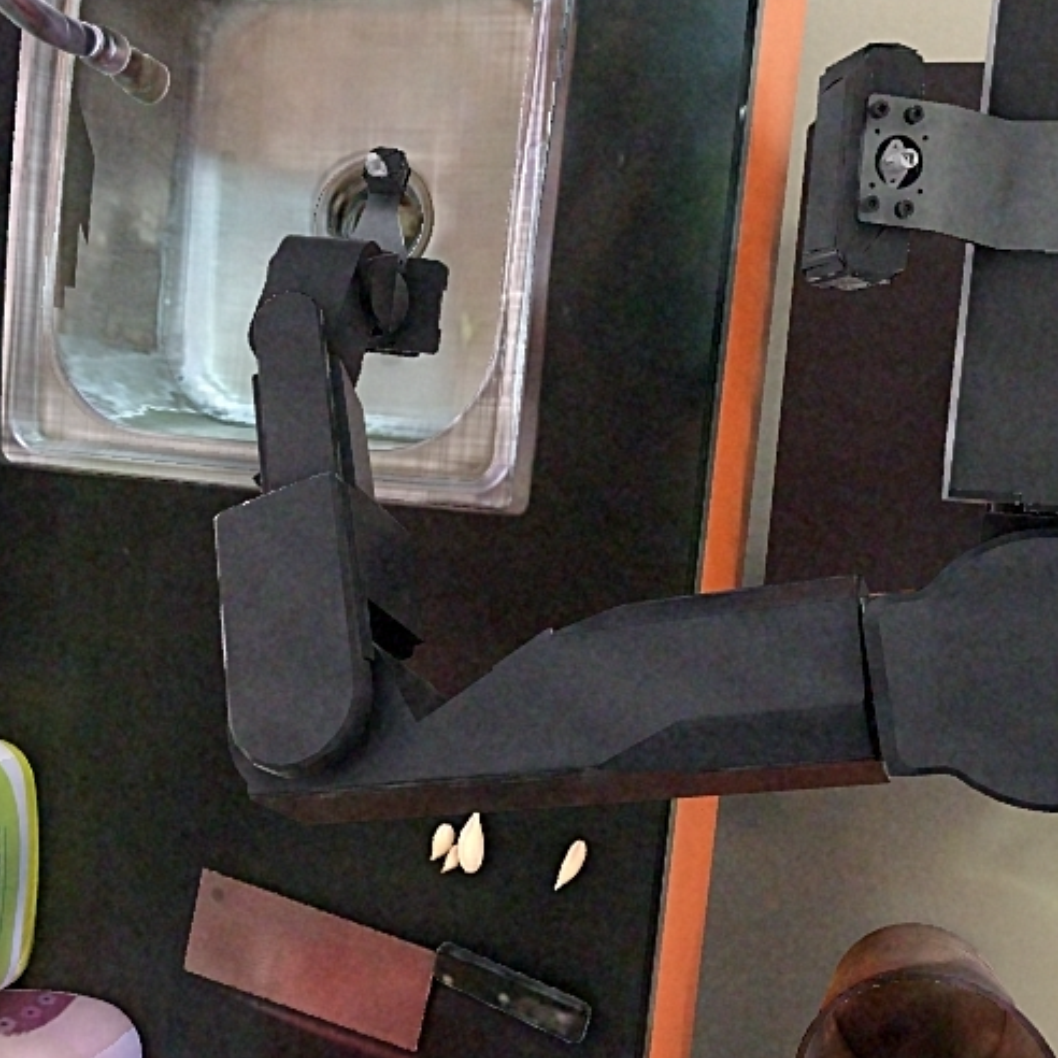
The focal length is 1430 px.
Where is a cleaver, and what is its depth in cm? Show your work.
Position in the image: (259, 925)
Edges: (368, 1036), (398, 937)
Apparent span = sqrt((398 - 368)^2 + (1036 - 937)^2) = 103 px
Physical span ≈ 7.6 cm
Distance = focal length * physical span / apparent span = 1430 * 7.6 / 103 = 105.5 cm
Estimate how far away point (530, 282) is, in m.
0.966
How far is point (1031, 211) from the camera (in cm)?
59.1
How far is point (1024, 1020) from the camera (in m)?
1.340
